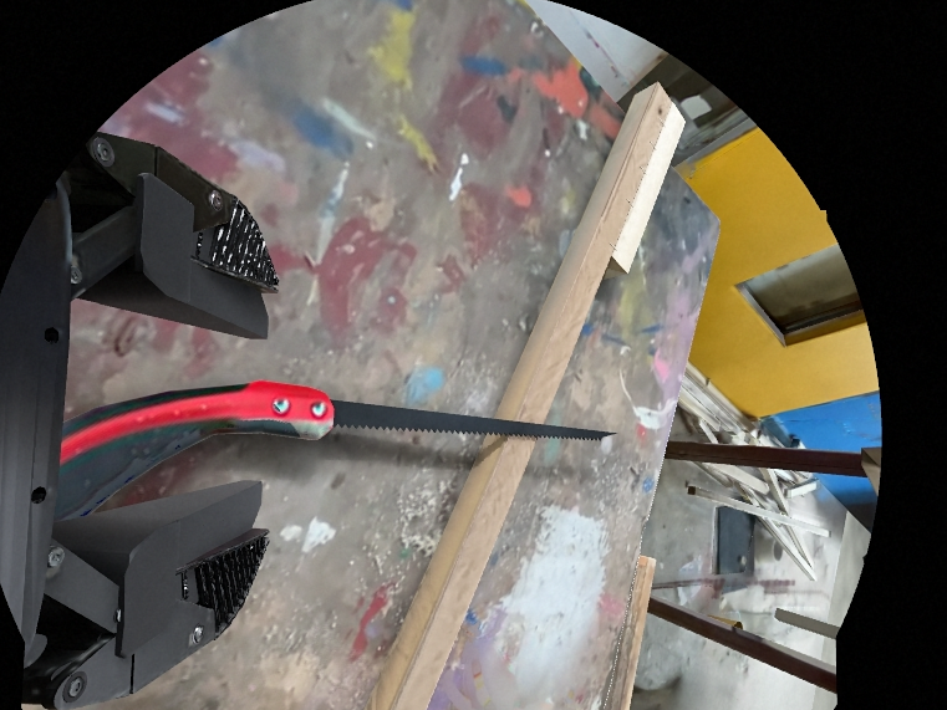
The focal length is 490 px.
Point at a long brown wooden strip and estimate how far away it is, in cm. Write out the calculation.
Location: (446, 573)
Edges: (412, 601), (461, 623)
Apparent size = sqrt((461 - 412)^2 + (623 - 601)^2) = 54 px
Actual size: about 3.5 cm
Distance = focal length * actual size / apparent size = 490 * 3.5 / 54 = 31.8 cm
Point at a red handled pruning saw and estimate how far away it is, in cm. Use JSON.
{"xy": [143, 427], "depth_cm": 22.2}
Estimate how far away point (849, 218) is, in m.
0.01
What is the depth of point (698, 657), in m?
1.49
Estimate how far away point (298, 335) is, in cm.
28.2
